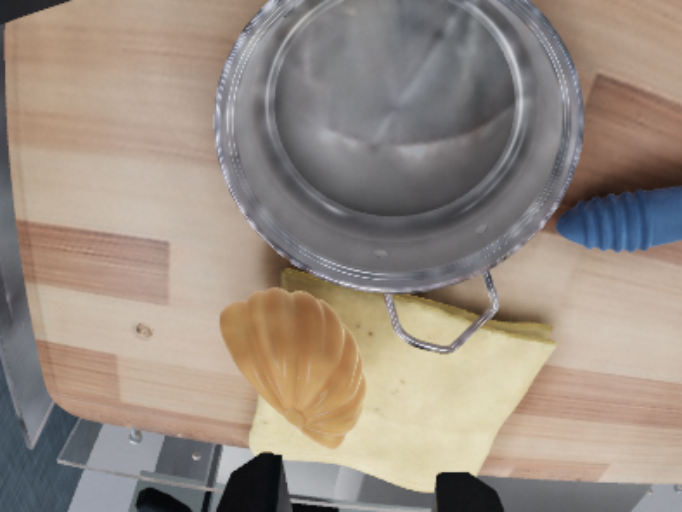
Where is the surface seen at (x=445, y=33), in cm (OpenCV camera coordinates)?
(3.0, -6.6, 15.6)

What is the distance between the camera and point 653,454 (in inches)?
10.02

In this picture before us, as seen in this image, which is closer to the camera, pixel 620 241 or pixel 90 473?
pixel 620 241

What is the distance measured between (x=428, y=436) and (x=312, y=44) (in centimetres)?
16.6

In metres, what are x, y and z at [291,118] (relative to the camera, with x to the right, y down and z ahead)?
(-0.015, -0.043, 0.172)

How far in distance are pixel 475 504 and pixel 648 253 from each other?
0.140m

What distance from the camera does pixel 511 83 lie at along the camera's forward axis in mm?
163

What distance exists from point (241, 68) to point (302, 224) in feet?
0.178

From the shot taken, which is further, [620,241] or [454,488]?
[620,241]

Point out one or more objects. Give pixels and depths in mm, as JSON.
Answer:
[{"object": "silver pot", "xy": [393, 116], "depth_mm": 171}, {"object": "orange food", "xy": [308, 364], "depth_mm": 162}]

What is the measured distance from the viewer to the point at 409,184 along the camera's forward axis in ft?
0.597

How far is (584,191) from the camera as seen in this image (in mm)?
182

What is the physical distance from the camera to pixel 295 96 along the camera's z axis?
0.168 m

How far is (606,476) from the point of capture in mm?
264

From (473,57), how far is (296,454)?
0.599 feet

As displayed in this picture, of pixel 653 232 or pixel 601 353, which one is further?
pixel 601 353

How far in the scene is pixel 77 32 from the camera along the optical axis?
15.8 cm

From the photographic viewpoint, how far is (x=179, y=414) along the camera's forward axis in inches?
9.60
